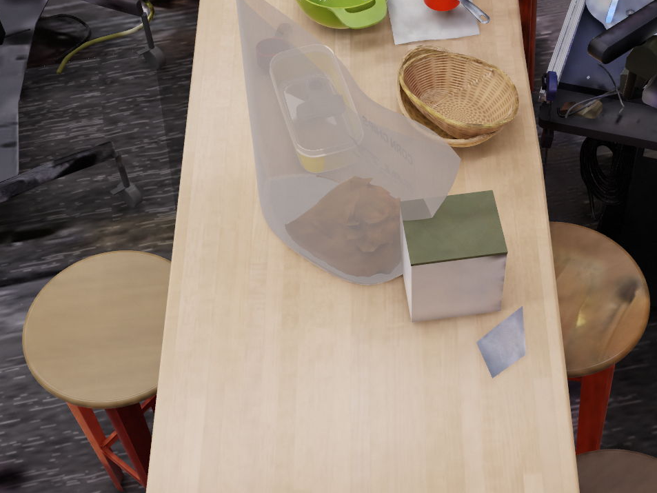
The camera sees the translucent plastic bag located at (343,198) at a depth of 176 cm.
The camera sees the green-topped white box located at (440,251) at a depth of 170 cm.
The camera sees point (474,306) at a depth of 180 cm.
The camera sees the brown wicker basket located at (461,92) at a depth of 207 cm.
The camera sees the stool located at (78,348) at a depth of 220 cm.
